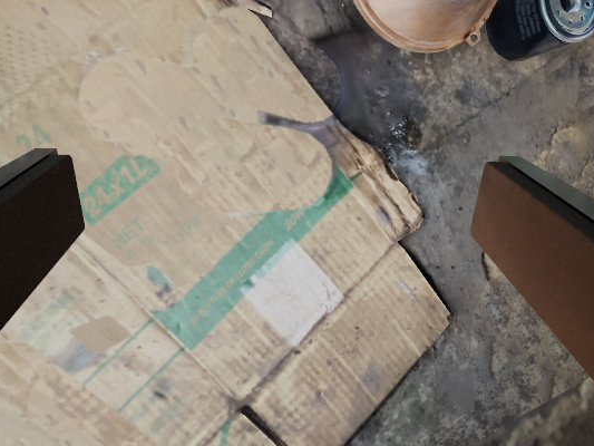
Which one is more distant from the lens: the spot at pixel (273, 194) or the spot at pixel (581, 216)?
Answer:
The spot at pixel (273, 194) is deeper.
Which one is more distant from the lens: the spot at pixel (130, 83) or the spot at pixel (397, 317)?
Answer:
The spot at pixel (397, 317) is deeper.
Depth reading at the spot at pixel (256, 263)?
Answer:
353 mm or so.
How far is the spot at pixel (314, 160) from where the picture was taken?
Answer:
Its depth is about 366 mm.
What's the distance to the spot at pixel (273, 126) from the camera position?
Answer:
I'd estimate 353 mm.
